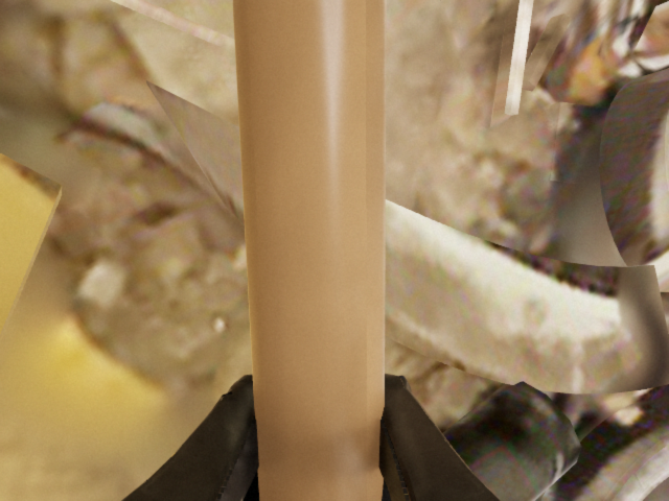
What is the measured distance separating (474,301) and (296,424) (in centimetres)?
13.2

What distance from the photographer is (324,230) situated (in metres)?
0.069

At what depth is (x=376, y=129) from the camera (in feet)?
0.228

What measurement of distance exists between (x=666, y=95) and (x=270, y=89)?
19.7 cm

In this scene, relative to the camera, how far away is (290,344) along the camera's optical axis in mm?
75

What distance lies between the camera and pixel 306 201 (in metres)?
0.068

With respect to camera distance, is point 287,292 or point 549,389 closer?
point 287,292

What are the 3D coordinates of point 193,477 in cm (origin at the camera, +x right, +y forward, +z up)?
(-1.6, 6.7, -2.5)

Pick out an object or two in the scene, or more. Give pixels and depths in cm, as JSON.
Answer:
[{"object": "thin off-white stick", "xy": [522, 20], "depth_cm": 21.6}]

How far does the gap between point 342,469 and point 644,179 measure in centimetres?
17.7

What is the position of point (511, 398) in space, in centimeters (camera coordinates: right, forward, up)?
(6.6, 22.6, -5.5)

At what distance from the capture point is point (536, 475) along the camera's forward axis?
21.1cm

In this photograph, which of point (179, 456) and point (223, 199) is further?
point (223, 199)

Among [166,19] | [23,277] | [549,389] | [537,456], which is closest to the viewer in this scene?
[23,277]

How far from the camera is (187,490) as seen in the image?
2.53 inches

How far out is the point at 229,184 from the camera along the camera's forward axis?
17.8 cm

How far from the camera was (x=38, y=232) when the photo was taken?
0.500ft

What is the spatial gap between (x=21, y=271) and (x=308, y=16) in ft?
0.395
